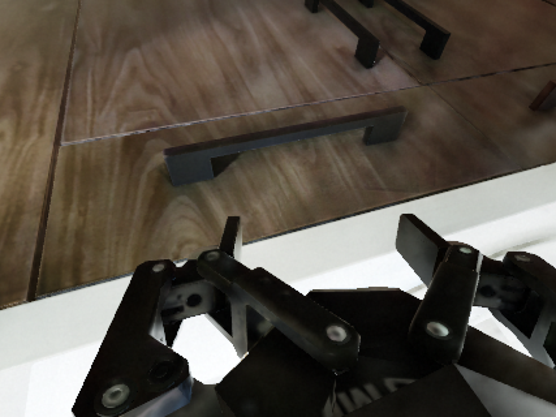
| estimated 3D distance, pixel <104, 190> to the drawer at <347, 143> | 8.7 inches |
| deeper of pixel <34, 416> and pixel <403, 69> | Pixel <403, 69> |
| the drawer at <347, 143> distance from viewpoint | 11.5 inches |
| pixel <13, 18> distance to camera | 17.2 inches |
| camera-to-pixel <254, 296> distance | 3.4 inches |
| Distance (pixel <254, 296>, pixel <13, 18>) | 23.6 inches |
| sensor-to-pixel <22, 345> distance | 6.8 inches |
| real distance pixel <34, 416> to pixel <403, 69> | 21.0 inches |
